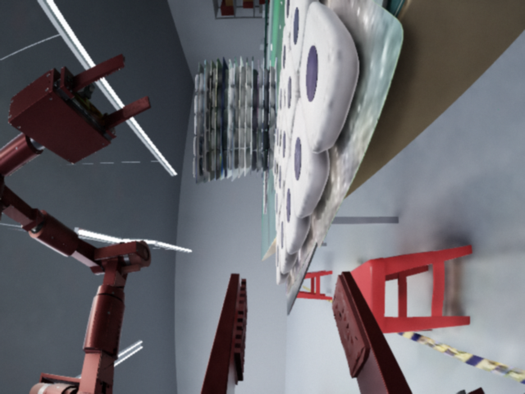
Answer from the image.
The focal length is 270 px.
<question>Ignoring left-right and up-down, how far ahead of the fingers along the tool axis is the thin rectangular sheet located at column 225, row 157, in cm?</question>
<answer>approx. 39.1 cm</answer>
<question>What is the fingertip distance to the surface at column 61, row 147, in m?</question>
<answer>approx. 0.395 m</answer>
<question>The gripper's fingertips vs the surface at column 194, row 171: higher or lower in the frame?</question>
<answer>lower</answer>
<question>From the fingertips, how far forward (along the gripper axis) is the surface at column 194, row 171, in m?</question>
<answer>approx. 0.371 m</answer>
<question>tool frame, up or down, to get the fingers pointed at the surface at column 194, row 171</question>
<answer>down</answer>
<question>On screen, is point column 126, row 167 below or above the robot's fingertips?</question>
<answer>above</answer>
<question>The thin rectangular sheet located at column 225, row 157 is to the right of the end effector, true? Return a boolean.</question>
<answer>false</answer>
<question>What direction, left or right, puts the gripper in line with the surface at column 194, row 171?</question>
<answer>left</answer>
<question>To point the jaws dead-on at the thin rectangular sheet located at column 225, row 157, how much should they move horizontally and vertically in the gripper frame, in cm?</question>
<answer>left: 8.3 cm; down: 2.4 cm</answer>
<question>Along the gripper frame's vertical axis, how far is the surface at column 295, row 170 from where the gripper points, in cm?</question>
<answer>up: 5.5 cm</answer>
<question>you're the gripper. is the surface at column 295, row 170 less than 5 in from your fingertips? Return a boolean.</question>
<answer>true</answer>
